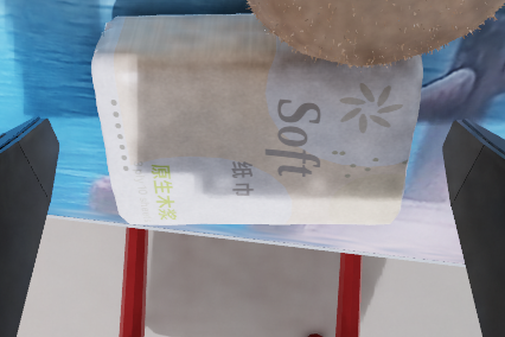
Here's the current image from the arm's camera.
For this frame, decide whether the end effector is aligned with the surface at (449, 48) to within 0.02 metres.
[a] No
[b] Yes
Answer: a
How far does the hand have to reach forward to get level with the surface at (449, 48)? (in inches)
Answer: 0.6 inches
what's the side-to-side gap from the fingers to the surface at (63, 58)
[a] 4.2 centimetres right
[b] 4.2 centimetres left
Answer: b
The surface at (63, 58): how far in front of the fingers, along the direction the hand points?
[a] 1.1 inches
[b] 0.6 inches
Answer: b
